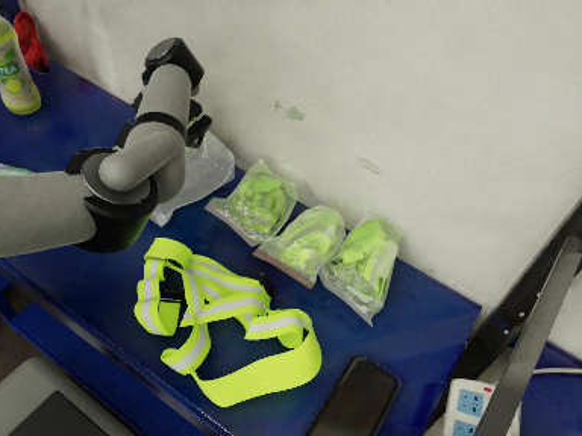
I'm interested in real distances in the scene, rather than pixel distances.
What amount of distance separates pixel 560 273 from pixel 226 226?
526mm

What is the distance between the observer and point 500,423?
0.447 meters

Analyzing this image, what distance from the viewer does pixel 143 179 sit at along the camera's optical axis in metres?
0.479

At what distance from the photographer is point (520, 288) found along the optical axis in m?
0.748

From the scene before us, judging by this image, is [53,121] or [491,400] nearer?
[491,400]

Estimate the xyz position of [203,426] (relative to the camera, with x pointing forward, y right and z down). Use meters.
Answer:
(0.673, -0.118, 0.283)

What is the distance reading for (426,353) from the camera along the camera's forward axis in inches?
29.18

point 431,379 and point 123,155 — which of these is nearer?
point 123,155

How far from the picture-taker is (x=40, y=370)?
4.082ft

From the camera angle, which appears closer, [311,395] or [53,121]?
[311,395]

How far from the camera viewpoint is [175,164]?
52.8 centimetres

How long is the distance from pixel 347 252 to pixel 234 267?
190 mm

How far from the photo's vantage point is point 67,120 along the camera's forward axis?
101.1 cm

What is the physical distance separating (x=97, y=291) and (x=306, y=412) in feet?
1.208

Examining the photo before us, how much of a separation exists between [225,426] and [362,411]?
0.187 metres

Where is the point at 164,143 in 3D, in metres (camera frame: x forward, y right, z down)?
(0.509, -0.130, -0.077)

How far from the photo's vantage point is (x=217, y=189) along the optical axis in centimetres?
92.1
